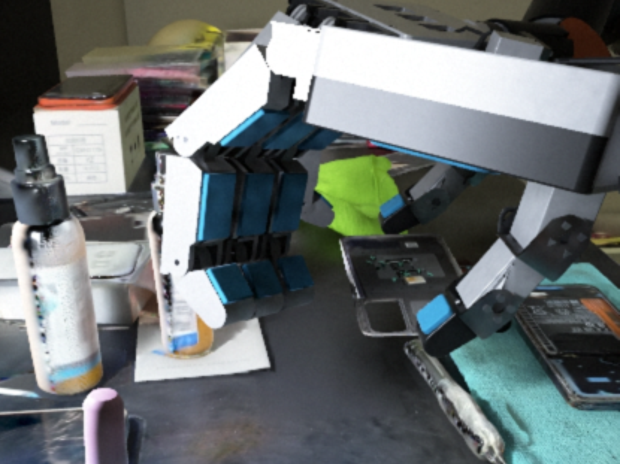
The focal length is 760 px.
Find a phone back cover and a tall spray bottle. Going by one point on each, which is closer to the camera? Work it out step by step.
Phone back cover: pixel (439, 255), depth: about 51.4 cm
Tall spray bottle: pixel (76, 348), depth: about 43.9 cm
Comparison: 43.9 < 51.4
Answer: tall spray bottle
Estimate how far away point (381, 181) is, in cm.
79.3
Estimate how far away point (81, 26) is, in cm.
189.0
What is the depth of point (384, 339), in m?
0.502
